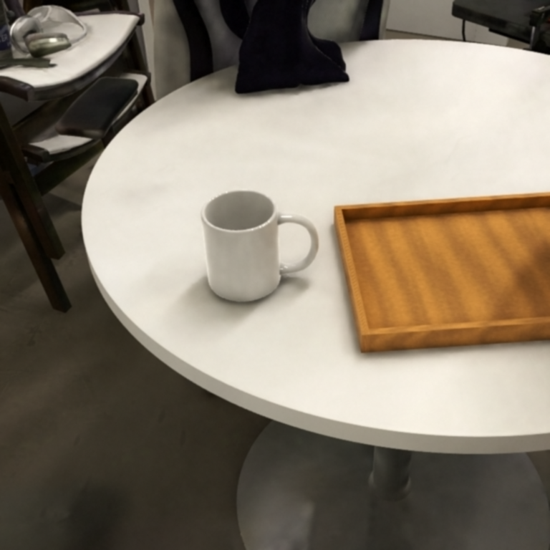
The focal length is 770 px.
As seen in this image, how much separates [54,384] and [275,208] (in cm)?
113.5

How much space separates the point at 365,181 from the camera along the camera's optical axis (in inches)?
40.49

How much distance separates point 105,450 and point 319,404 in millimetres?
1011

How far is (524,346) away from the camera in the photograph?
2.549 ft

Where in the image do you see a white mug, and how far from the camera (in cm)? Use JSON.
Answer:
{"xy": [230, 228], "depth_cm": 87.3}

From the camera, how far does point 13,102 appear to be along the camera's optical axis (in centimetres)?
205.2

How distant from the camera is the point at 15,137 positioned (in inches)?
66.84

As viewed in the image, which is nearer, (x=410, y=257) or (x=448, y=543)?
(x=410, y=257)

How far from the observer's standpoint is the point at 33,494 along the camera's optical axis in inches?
60.82

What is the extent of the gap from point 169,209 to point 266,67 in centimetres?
34.6

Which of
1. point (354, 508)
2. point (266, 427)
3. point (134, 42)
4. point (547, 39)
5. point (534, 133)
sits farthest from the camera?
point (134, 42)

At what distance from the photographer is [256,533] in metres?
1.45

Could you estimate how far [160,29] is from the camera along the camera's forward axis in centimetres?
128.1

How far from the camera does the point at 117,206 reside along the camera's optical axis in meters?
1.00

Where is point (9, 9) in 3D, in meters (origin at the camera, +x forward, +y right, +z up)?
(2.063, -0.712, 0.712)

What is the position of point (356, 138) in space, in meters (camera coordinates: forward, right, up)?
(1.119, 0.118, 0.199)

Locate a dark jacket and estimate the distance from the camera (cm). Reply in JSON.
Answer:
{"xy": [265, 49], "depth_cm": 119.6}

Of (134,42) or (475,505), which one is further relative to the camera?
(134,42)

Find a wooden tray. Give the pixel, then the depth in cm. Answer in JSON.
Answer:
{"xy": [529, 332], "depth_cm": 77.5}

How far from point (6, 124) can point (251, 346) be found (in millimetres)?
1115
